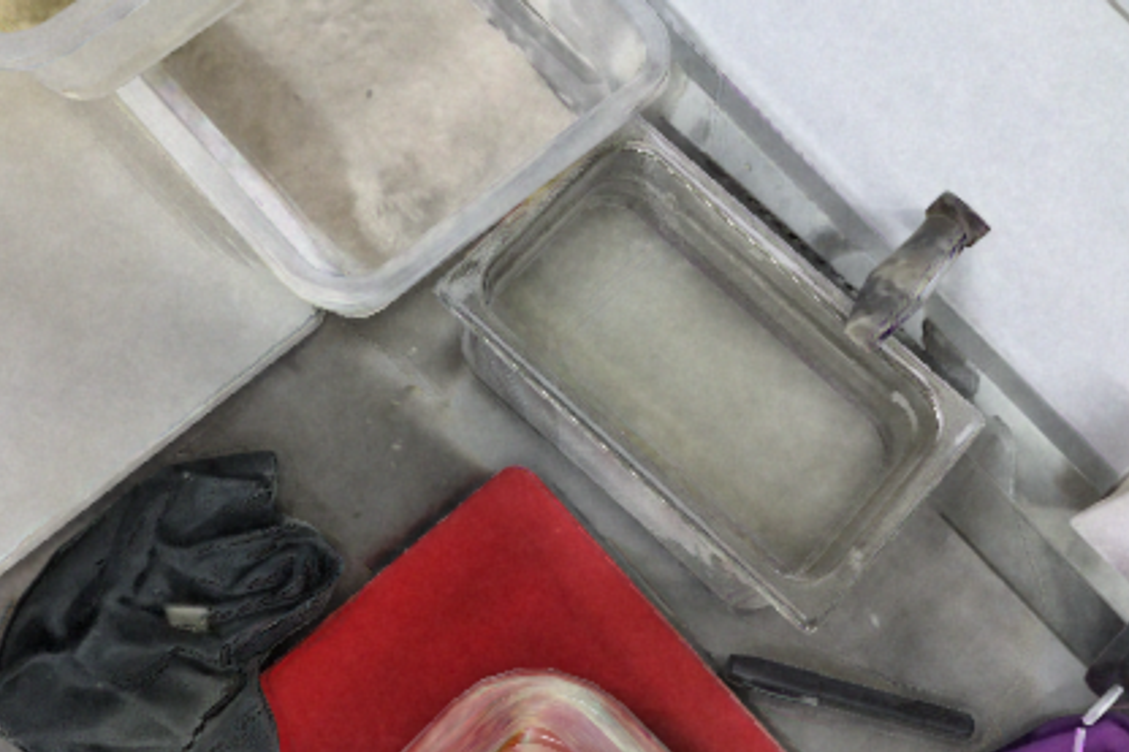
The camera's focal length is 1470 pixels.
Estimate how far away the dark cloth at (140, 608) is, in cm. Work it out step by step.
Physical size ~ 13.0 cm
Endpoints: (38, 575), (270, 650)
Size in pixels = sqrt((270 - 38)**2 + (650 - 575)**2) = 244 px
Depth = focal length * physical size / size in pixels = 1470 * 13.0 / 244 = 78.3 cm
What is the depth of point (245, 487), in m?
0.788
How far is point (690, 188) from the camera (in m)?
0.800
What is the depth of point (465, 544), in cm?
80.5
